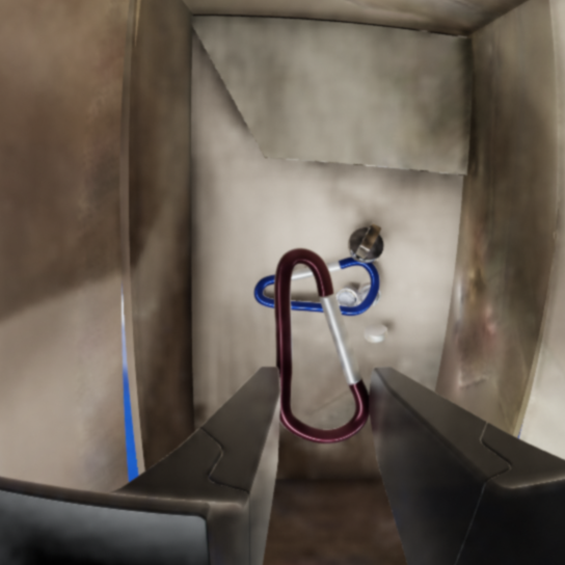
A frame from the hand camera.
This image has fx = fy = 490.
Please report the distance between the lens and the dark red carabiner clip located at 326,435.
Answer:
Depth: 10.9 centimetres.
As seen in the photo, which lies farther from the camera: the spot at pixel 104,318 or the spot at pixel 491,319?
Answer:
The spot at pixel 491,319 is more distant.
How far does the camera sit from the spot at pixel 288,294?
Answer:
Approximately 10.5 centimetres.
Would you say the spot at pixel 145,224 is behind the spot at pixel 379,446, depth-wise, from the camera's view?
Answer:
yes
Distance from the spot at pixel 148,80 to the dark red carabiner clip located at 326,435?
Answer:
The distance is about 9.6 centimetres.
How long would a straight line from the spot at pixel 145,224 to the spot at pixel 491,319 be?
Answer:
Estimated: 10.9 centimetres.
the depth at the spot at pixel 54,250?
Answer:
The camera is 9.7 centimetres from the spot at pixel 54,250.
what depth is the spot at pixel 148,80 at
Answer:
Its depth is about 11.2 centimetres.
